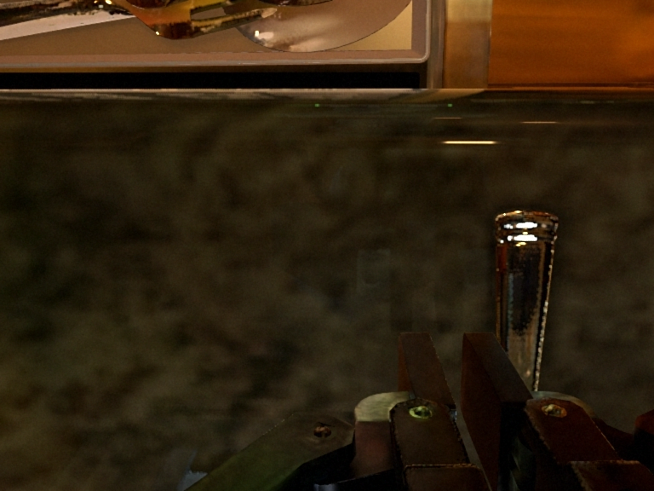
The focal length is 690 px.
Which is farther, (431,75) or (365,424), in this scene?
(431,75)

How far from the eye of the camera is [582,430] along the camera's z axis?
11.7 cm

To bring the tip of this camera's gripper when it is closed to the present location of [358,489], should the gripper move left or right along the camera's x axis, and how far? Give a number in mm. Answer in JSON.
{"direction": "left", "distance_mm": 24}

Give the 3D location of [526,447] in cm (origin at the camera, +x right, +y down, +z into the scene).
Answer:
(3.6, 3.6, 12.3)

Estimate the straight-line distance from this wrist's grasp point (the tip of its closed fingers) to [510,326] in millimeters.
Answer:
27

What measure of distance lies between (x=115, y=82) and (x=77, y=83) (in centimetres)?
1.9

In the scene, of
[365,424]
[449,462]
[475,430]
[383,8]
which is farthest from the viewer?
[383,8]

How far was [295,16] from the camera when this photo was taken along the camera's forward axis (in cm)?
31.1

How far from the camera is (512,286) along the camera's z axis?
183 mm

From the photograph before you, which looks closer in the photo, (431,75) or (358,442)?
(358,442)

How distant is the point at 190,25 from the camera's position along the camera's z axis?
0.300 meters

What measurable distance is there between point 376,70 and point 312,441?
239 mm

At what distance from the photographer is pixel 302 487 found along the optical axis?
0.354ft

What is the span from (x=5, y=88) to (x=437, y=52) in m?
0.205

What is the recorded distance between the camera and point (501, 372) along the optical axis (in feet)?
0.474

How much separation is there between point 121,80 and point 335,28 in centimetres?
10.4

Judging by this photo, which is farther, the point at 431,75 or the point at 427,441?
the point at 431,75

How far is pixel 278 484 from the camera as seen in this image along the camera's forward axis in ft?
0.339

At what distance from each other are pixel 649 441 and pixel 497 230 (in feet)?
0.250

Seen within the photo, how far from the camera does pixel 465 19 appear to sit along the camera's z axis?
25.3 centimetres

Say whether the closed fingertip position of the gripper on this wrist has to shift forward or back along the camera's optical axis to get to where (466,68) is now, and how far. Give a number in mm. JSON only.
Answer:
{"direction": "forward", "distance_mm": 88}

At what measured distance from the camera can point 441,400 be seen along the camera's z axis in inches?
5.22

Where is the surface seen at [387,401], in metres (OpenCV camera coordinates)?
(0.012, 0.031, 0.139)

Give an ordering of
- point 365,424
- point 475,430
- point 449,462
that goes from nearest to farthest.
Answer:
point 449,462, point 365,424, point 475,430

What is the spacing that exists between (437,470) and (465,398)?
6.7 cm

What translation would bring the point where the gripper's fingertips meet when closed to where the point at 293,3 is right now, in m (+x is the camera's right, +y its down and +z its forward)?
(-0.042, -0.126, 0.104)

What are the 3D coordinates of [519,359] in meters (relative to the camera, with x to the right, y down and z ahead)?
(0.052, 0.031, 0.187)
